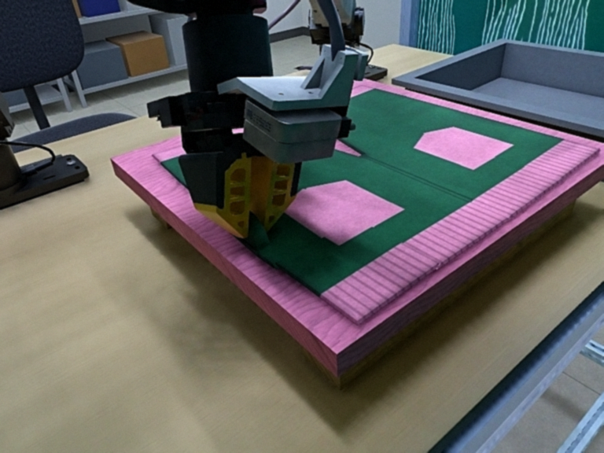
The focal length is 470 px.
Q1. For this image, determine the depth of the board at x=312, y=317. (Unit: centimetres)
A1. 27.7cm

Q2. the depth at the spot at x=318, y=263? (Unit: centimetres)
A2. 31.1cm

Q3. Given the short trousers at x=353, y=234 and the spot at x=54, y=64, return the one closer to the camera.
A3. the short trousers at x=353, y=234

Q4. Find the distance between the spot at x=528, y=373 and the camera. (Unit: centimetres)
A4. 34.2cm

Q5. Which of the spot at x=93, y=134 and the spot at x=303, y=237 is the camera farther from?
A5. the spot at x=93, y=134

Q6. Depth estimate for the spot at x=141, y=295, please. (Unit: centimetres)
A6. 40.9cm

